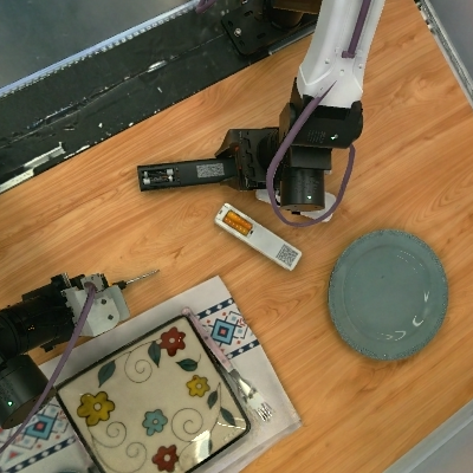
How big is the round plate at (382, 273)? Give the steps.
Physical span ≈ 22.2 cm
Edge pixels: (387, 229), (387, 360)
Span in the image = 360 − 229 = 131 px
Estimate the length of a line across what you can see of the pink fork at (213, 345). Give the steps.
Physical span ≈ 17.0 cm
Edge pixels: (185, 307), (248, 392)
Span in the image = √((248 − 185)² + (392 − 307)²) = 106 px
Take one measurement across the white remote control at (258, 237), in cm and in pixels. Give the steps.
Physical span ≈ 14.8 cm
Edge pixels: (219, 211), (296, 262)
Span in the image = √((296 − 219)² + (262 − 211)²) = 92 px
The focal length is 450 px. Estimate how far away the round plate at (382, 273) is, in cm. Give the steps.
Depth = focal length × physical span ÷ span in the image = 450 × 22.2 ÷ 131 = 76.3 cm
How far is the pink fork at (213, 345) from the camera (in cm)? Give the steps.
Depth = focal length × physical span ÷ span in the image = 450 × 17.0 ÷ 106 = 72.2 cm
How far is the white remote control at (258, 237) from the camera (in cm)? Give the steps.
Depth = focal length × physical span ÷ span in the image = 450 × 14.8 ÷ 92 = 72.4 cm
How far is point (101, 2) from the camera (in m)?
0.68
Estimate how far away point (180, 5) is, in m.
0.71
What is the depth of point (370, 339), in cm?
75.4
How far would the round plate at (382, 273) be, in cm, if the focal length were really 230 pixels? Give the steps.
Depth = focal length × physical span ÷ span in the image = 230 × 22.2 ÷ 131 = 39.0 cm
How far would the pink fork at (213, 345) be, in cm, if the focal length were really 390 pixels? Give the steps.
Depth = focal length × physical span ÷ span in the image = 390 × 17.0 ÷ 106 = 62.5 cm
